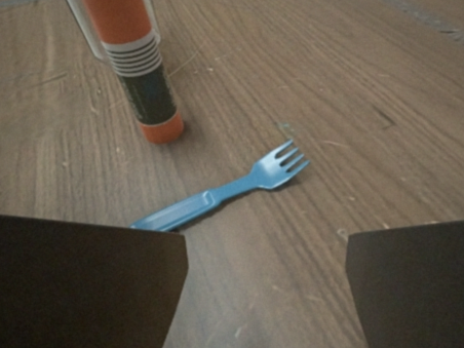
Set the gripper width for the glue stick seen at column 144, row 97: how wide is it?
2.6 centimetres.

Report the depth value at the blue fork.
17.3 centimetres.

